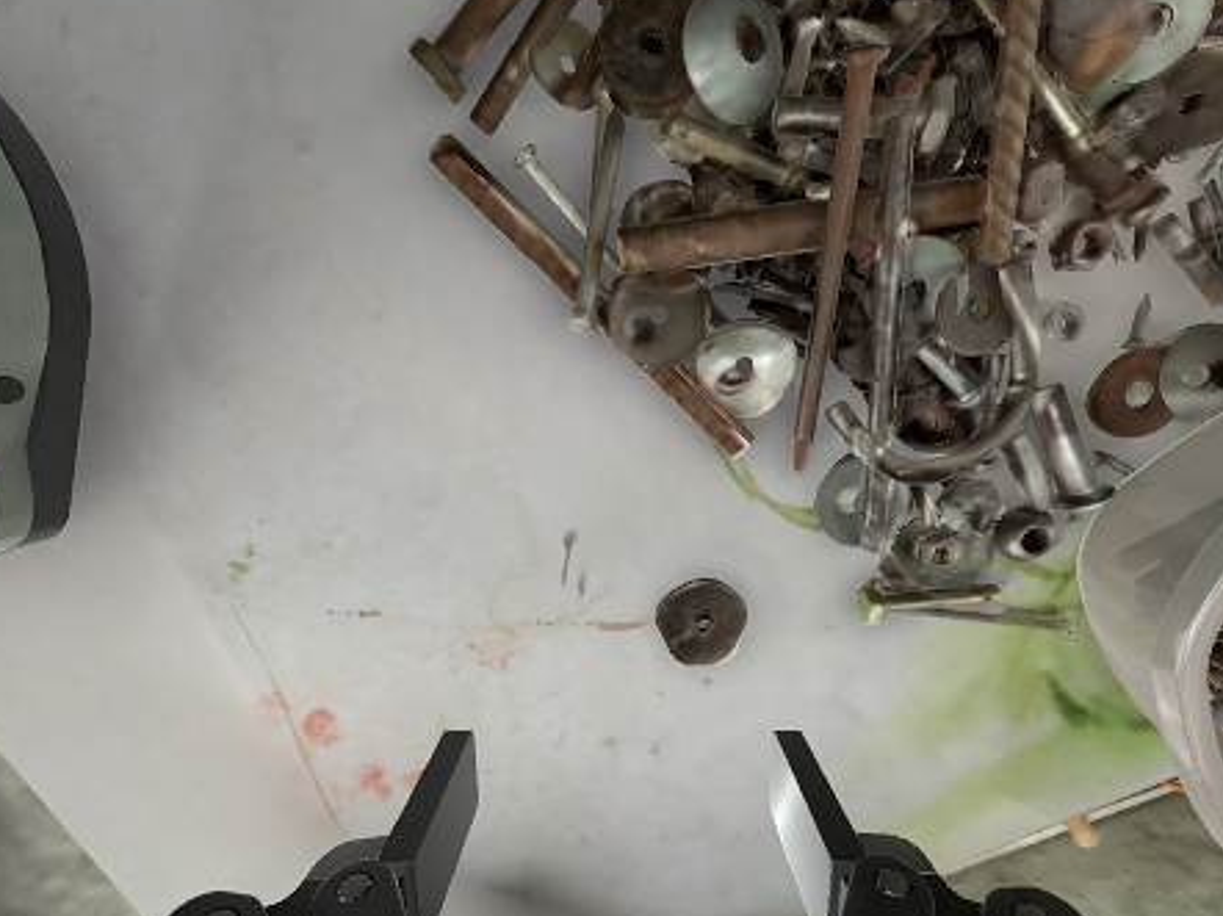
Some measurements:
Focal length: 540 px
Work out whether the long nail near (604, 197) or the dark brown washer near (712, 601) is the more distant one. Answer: dark brown washer
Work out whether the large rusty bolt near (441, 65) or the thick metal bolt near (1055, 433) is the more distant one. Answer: thick metal bolt
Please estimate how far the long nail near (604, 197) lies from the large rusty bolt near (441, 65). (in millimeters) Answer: 56
